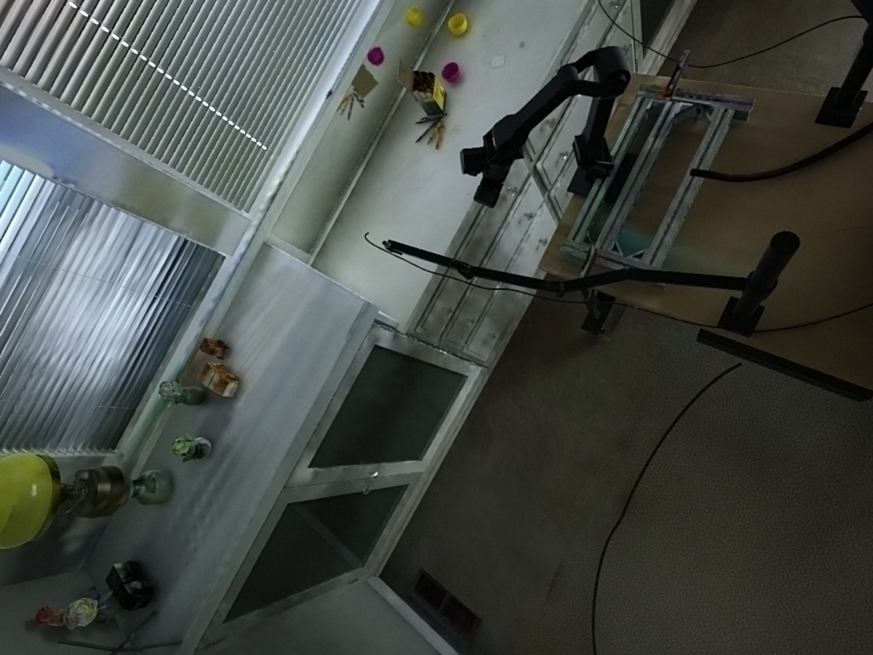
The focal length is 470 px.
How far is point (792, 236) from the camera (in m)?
0.67
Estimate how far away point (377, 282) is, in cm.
147.3
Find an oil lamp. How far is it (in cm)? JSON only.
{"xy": [99, 484], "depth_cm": 118.2}
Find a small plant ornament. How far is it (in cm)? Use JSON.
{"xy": [186, 447], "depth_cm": 127.2}
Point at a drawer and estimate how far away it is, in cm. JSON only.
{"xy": [504, 253], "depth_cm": 172.4}
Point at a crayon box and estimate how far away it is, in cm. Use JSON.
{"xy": [435, 107], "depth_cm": 147.4}
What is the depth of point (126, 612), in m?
1.34
